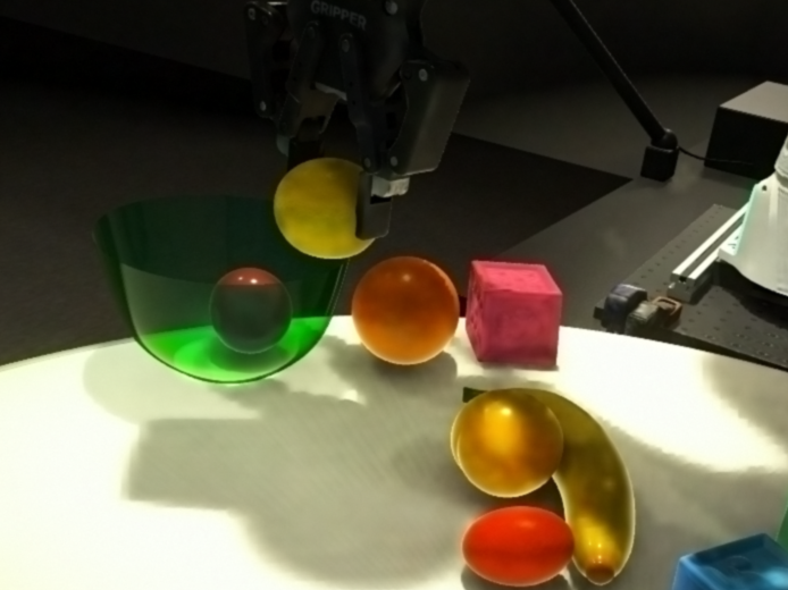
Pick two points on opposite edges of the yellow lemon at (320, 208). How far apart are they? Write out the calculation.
Actual size ≈ 5.3 cm
Edge pixels: (313, 160), (329, 258)
Size in pixels = sqrt((329 - 313)^2 + (258 - 160)^2) = 99 px
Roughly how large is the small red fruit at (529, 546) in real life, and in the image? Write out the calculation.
Actual size ≈ 5.4 cm
Edge pixels: (460, 546), (574, 546)
Size in pixels = 574 - 460 = 114 px
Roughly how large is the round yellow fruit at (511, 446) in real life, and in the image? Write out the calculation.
Actual size ≈ 5.9 cm
Edge pixels: (467, 402), (546, 481)
Size in pixels = sqrt((546 - 467)^2 + (481 - 402)^2) = 112 px
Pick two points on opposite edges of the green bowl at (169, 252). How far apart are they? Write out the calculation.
Actual size ≈ 13.0 cm
Edge pixels: (109, 289), (342, 289)
Size in pixels = 342 - 109 = 233 px
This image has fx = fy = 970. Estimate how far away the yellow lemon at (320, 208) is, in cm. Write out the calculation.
Distance from the camera = focal length * actual size / size in pixels = 970 * 5.3 / 99 = 51.9 cm
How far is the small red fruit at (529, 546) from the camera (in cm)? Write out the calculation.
Distance from the camera = focal length * actual size / size in pixels = 970 * 5.4 / 114 = 45.9 cm
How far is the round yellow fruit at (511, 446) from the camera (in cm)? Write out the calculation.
Distance from the camera = focal length * actual size / size in pixels = 970 * 5.9 / 112 = 51.1 cm
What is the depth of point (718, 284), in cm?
103.9
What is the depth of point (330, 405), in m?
0.60
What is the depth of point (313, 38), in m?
0.49
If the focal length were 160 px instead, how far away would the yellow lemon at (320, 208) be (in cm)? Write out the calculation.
Distance from the camera = focal length * actual size / size in pixels = 160 * 5.3 / 99 = 8.6 cm
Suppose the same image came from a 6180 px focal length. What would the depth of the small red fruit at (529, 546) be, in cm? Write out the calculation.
Distance from the camera = focal length * actual size / size in pixels = 6180 * 5.4 / 114 = 292.7 cm
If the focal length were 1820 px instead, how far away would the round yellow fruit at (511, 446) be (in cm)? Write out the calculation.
Distance from the camera = focal length * actual size / size in pixels = 1820 * 5.9 / 112 = 95.9 cm
